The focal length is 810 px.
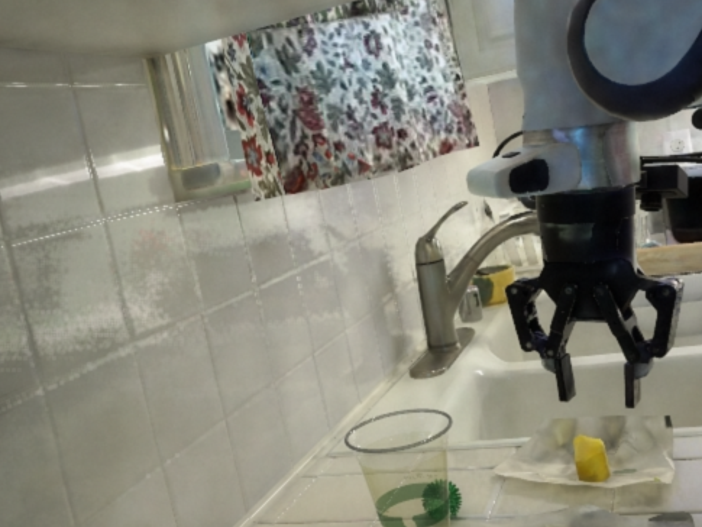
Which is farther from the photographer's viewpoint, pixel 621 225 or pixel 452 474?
pixel 452 474

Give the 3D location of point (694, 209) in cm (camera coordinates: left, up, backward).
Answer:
(-71.3, 11.3, -165.8)

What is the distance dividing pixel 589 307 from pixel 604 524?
0.614 ft

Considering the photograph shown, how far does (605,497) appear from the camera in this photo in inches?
28.93

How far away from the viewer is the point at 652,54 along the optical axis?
1.510 ft

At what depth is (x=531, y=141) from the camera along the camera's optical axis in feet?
2.01

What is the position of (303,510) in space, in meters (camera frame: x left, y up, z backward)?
(0.049, -0.256, -0.847)

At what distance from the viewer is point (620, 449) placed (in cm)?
79.8

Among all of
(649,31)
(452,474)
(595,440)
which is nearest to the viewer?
(649,31)

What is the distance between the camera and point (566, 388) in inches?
26.20

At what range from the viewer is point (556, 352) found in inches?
25.94

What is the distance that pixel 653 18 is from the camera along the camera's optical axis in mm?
456

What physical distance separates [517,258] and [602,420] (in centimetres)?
115.3

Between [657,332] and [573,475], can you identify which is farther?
[573,475]

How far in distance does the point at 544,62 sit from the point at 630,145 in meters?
0.09

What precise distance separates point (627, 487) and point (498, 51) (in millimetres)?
1374

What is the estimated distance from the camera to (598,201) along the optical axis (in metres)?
0.60
